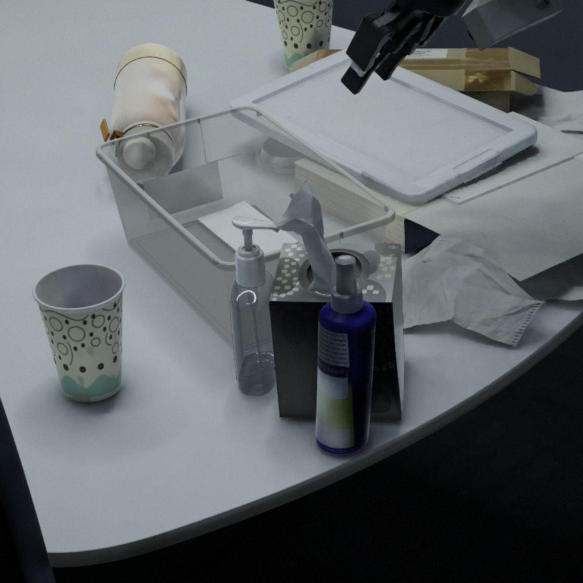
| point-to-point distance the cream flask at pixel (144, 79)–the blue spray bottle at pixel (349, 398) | 0.71 m |
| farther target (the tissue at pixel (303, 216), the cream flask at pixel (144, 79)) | the cream flask |
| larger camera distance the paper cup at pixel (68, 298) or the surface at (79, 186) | the surface at (79, 186) |
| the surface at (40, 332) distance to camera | 1.83 m |
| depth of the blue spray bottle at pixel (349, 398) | 1.58 m |
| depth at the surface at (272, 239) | 1.96 m |
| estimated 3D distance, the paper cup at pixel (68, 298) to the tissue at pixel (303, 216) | 0.27 m |
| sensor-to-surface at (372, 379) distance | 1.59 m |
